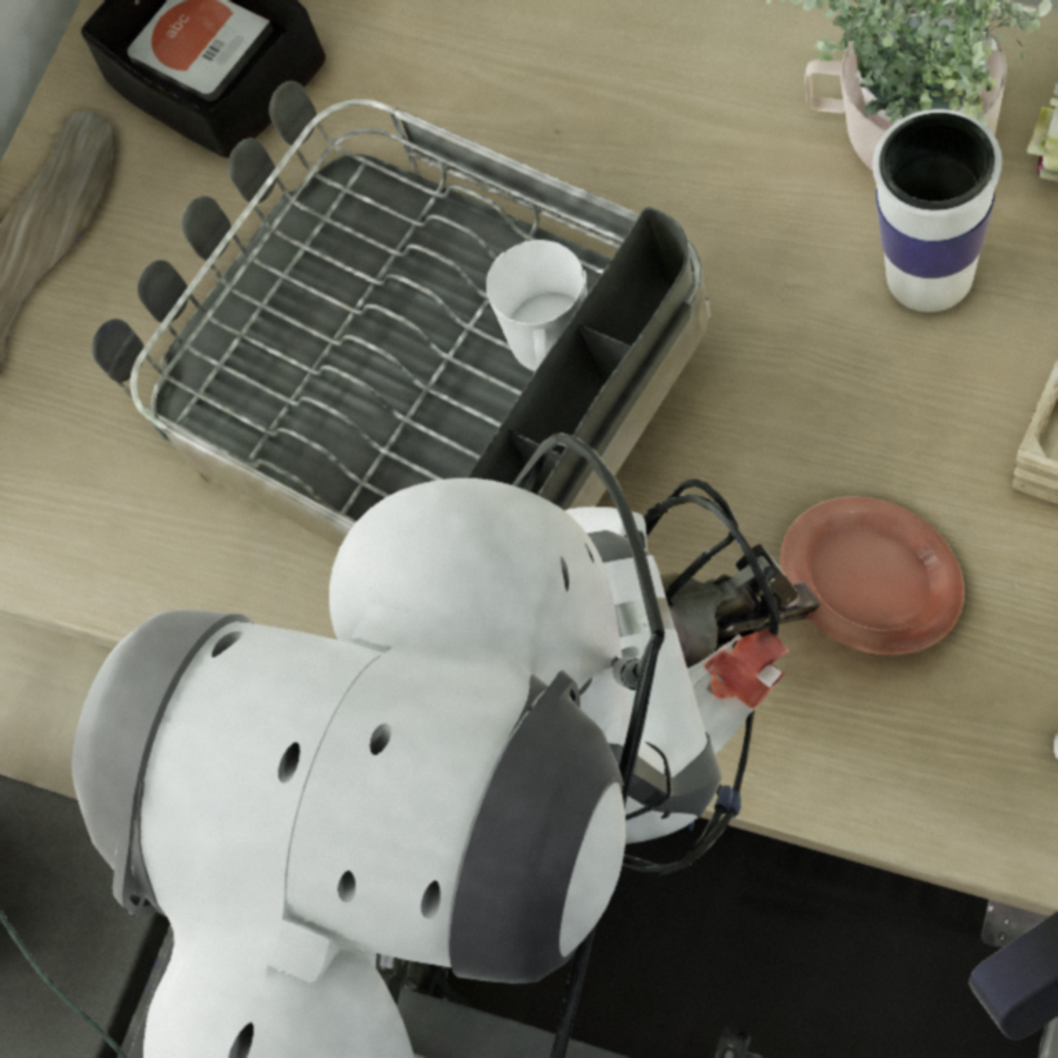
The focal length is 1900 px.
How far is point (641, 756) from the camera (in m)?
0.972
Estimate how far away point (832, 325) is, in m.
1.500
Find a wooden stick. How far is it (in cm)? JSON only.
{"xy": [58, 192], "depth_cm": 166.4}
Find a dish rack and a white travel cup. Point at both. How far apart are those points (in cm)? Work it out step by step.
Dish rack: pixel (120, 350), depth ≈ 146.5 cm
White travel cup: pixel (958, 154), depth ≈ 139.9 cm
Gap in the image plane ≈ 64.4 cm
Depth gap = 146.5 - 139.9 = 6.6 cm
Total distance = √(gap in the image plane² + depth gap²) = √(64.4² + 6.6²) = 64.7 cm
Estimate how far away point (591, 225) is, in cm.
147.3
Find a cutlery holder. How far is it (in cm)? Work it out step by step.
Position in the image: (594, 353)
Edge pixels: (557, 339), (641, 393)
Apparent size = √((641 - 557)² + (393 - 339)²) = 100 px
Actual size ≈ 7.3 cm
Depth = focal length × actual size / apparent size = 1900 × 7.3 / 100 = 138.7 cm
